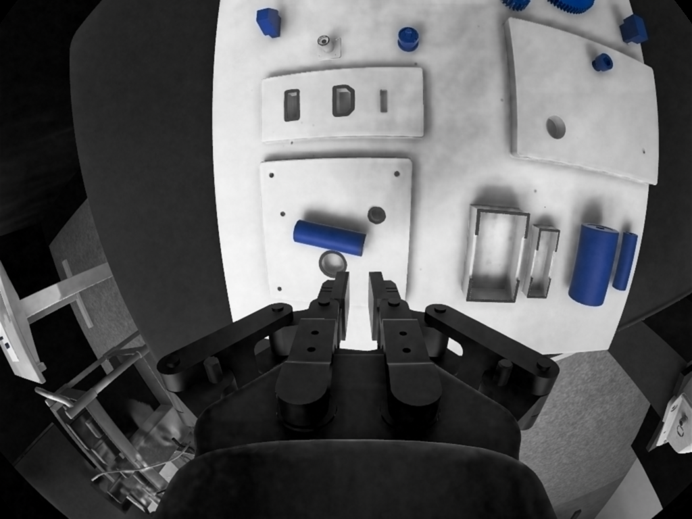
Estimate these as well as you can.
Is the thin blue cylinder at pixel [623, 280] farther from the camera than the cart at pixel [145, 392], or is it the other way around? the cart
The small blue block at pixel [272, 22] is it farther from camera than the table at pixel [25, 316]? nope
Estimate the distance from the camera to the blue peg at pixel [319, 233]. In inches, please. 7.6 inches
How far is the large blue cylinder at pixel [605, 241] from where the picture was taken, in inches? 5.7 inches
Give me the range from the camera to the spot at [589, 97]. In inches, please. 5.2 inches
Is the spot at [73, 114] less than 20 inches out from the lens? yep
